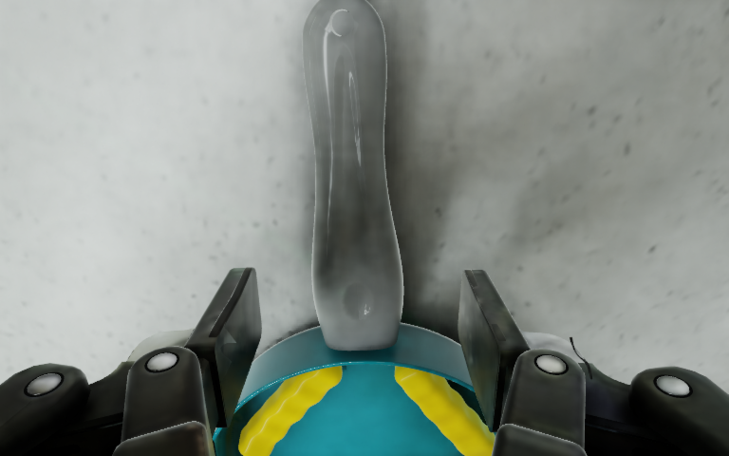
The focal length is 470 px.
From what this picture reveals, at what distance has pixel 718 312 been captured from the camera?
162 mm

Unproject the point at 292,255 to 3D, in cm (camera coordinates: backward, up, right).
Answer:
(-15.4, -0.9, -2.4)

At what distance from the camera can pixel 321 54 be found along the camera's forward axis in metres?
0.107

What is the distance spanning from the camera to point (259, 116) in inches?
5.38

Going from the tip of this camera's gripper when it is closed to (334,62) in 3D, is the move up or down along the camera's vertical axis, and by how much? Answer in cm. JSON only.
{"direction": "up", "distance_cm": 5.5}

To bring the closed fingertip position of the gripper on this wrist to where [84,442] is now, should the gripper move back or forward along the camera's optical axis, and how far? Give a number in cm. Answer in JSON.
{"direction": "back", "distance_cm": 5.6}

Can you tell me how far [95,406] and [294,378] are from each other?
0.085 metres

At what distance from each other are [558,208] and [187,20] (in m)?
0.122

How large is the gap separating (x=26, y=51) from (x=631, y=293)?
0.658 feet

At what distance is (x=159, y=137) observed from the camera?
0.457ft

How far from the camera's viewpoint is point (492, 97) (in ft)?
0.440

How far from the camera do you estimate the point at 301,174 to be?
143mm

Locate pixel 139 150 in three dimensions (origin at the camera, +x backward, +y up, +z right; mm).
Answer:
(-141, 23, -68)

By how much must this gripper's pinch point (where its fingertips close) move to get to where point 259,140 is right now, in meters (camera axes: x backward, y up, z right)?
(-0.005, 0.044, -0.029)

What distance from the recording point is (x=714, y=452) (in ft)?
0.220

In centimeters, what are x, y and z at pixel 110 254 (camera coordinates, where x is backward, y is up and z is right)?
(-15.5, -0.9, -8.4)

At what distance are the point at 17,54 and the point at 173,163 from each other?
5.0 centimetres

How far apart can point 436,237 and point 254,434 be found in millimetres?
95

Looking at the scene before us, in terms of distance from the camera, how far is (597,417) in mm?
80

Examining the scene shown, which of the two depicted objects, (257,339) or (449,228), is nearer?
(257,339)

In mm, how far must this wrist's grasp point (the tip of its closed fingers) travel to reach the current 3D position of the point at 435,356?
36

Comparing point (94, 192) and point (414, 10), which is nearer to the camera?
point (414, 10)

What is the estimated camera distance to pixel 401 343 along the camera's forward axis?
0.486 ft

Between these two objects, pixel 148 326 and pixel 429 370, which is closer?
pixel 429 370

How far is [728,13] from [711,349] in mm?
113
